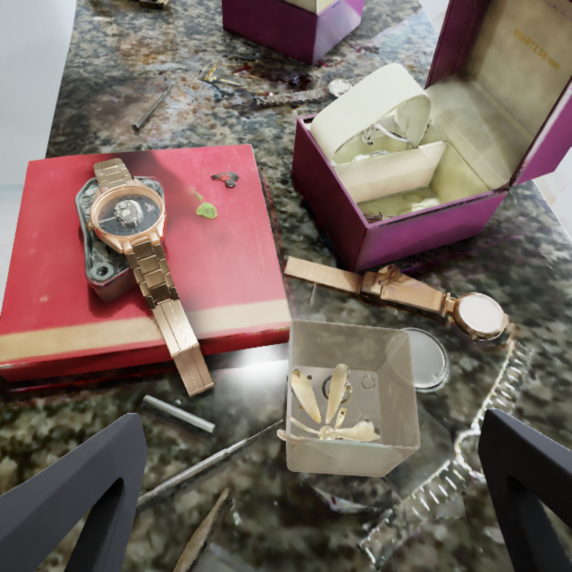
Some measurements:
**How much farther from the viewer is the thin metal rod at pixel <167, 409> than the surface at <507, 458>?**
~14.4 cm

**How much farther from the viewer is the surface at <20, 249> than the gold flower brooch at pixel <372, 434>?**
~4.5 cm

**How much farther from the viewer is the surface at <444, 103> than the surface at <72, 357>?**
~9.3 cm

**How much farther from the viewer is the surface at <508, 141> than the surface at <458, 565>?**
~8.7 cm

